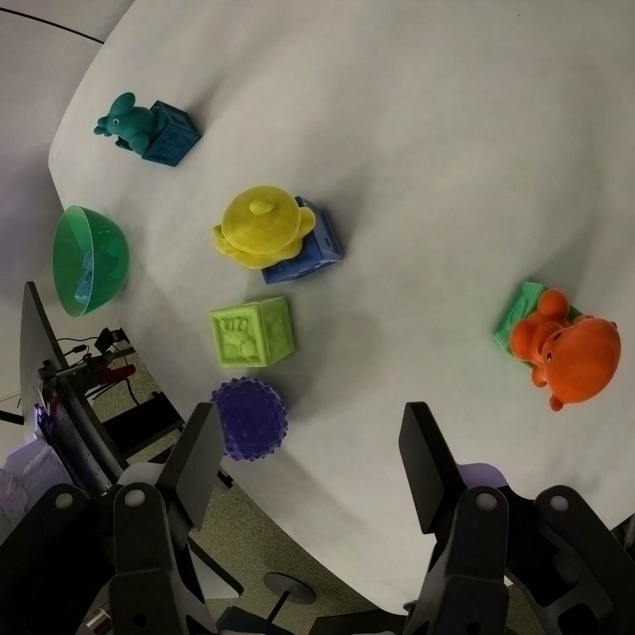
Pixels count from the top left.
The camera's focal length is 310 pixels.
(1) Let's figure out how wide the light green block located at x=261, y=335 is. Measure in cm.
Solution: approximately 7.4cm
(2) Work out how far the green bowl located at x=84, y=234 is from the camera's viewpoint. Measure in cm.
Solution: approximately 37.1cm
(3) Tell me: the coat stand or the light green block located at x=261, y=335, which is nearer the camera?
Solution: the light green block
